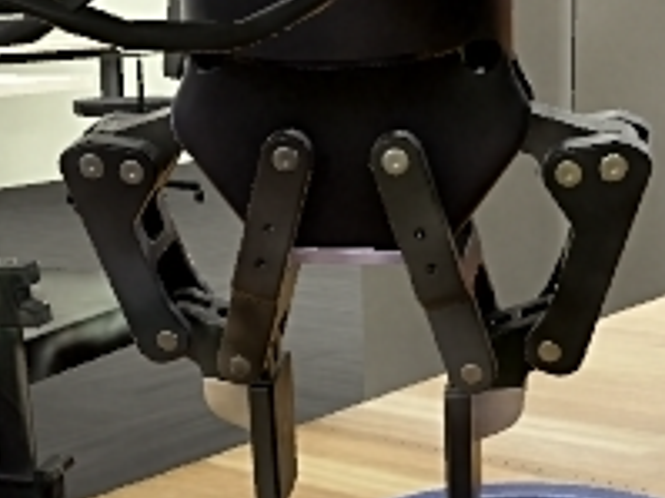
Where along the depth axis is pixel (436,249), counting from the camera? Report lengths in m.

About 0.362 metres.

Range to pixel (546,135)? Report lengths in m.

About 0.362 metres.

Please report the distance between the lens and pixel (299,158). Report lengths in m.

About 0.361 metres.

